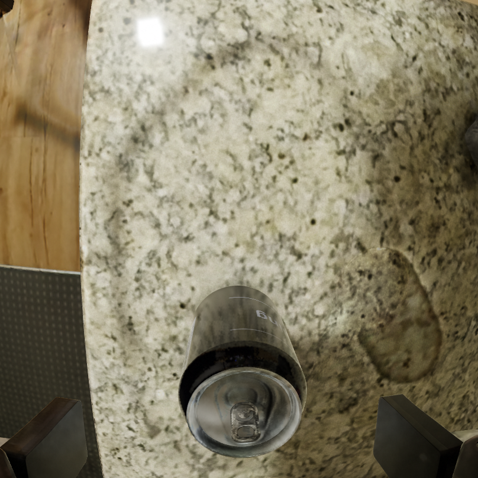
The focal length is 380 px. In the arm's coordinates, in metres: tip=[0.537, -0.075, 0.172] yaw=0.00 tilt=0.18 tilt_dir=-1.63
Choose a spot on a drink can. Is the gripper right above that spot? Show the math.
Drink can: pixel (250, 362)
Going straight down, the gripper lands at: (226, 278)
Gap right in the picture ≈ 0.010 m
Gap up in the picture ≈ -0.009 m
Picture right, in the arm's axes = (cos(yaw), sin(yaw)) = (cos(0.00), sin(0.00)) = (1.000, 0.000)
Picture up, in the arm's axes = (-sin(yaw), cos(yaw)) = (0.000, 1.000)
Move = gap right × picture right + gap up × picture up = 0.010 × (1.000, 0.000) + (-0.009) × (0.000, 1.000) = (0.010, -0.009) m
Goal = tip + move = (0.537, -0.075) + (0.010, -0.009) = (0.547, -0.084) m
Distance to move = √(0.010² + (-0.009)²) = 0.013 m
Lined up (within 0.02 m)? 0.013 < 0.02, so yes
